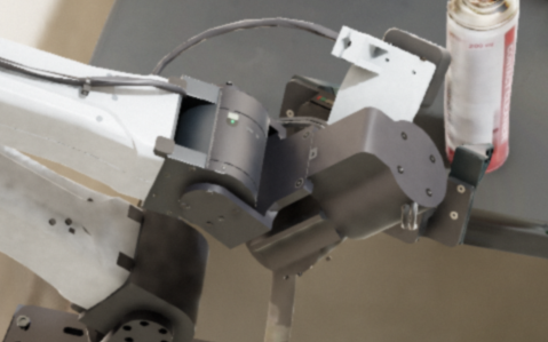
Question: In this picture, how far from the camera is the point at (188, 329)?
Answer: 1.49 metres

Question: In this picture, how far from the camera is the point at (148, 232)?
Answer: 1.48 metres

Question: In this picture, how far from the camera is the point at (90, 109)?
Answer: 1.35 metres

